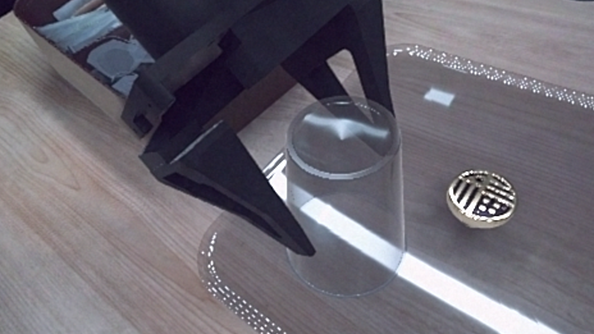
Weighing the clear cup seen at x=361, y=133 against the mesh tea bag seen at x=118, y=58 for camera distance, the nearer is the clear cup.
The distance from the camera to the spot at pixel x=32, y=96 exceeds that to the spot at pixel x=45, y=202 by 8 centimeters.
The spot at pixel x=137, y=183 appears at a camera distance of 29 centimeters.
